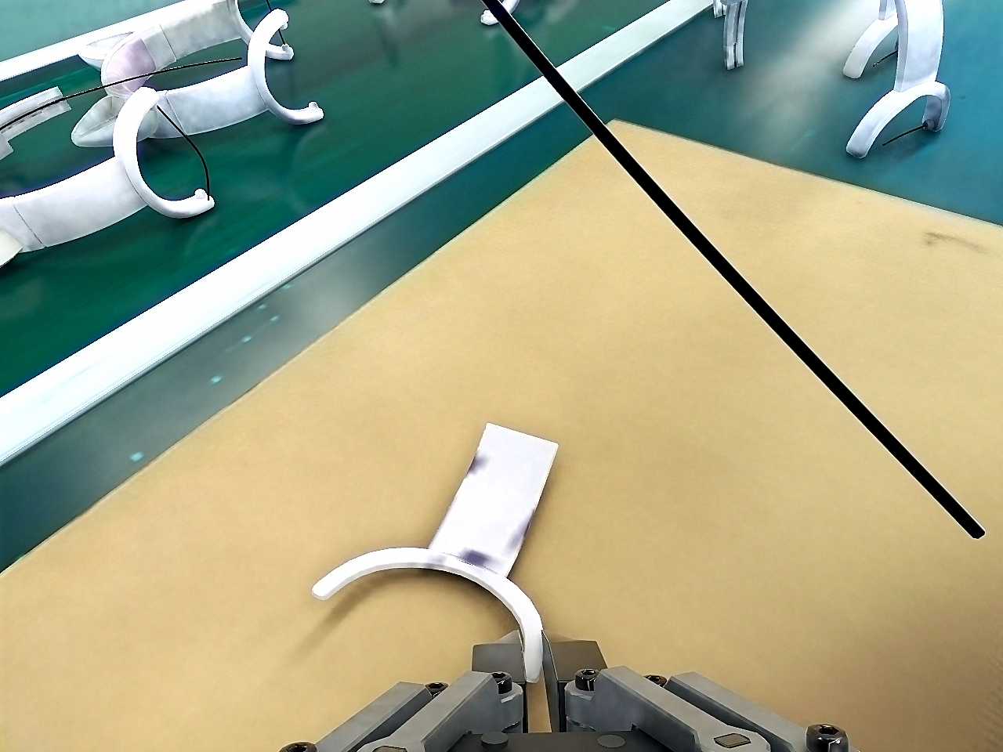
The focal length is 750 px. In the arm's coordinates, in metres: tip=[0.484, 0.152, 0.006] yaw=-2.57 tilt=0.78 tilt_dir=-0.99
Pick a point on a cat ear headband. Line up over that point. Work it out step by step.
Cat ear headband: at (56, 215)
Where the gripper would land: (529, 646)
Gap right in the image ≈ -0.230 m
Gap up in the image ≈ 0.236 m
Image right, in the arm's axes = (cos(yaw), sin(yaw)) = (cos(-2.57), sin(-2.57)) = (-0.841, -0.541)
Image up, in the arm's axes = (-sin(yaw), cos(yaw)) = (0.541, -0.841)
Move = gap right × image right + gap up × image up = -0.230 × (-0.841, -0.541) + 0.236 × (0.541, -0.841) = (0.321, -0.074) m
Goal = tip + move = (0.484, 0.152) + (0.321, -0.074) = (0.805, 0.078) m
Distance to move = √(0.321² + (-0.074)²) = 0.329 m
Lined up before moving (within 0.02 m)? 0.329 ≥ 0.02, so no
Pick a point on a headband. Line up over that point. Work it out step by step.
Headband: at (197, 110)
Where the gripper would land: (529, 646)
Gap right in the image ≈ -0.191 m
Gap up in the image ≈ 0.363 m
Image right, in the arm's axes = (cos(yaw), sin(yaw)) = (cos(-2.57), sin(-2.57)) = (-0.841, -0.541)
Image up, in the arm's axes = (-sin(yaw), cos(yaw)) = (0.541, -0.841)
Move = gap right × image right + gap up × image up = -0.191 × (-0.841, -0.541) + 0.363 × (0.541, -0.841) = (0.357, -0.202) m
Goal = tip + move = (0.484, 0.152) + (0.357, -0.202) = (0.841, -0.050) m
Distance to move = √(0.357² + (-0.202)²) = 0.410 m
Lined up before moving (within 0.02 m)? 0.410 ≥ 0.02, so no
